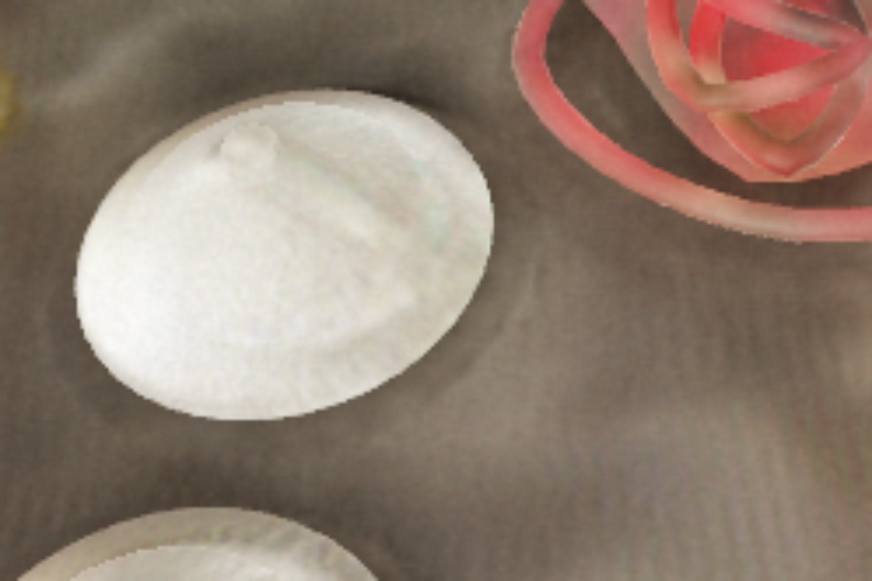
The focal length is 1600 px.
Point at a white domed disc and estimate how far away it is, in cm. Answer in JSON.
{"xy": [344, 292], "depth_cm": 10.2}
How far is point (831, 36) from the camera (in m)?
0.11
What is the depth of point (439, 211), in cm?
10.8
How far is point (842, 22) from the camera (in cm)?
11.1
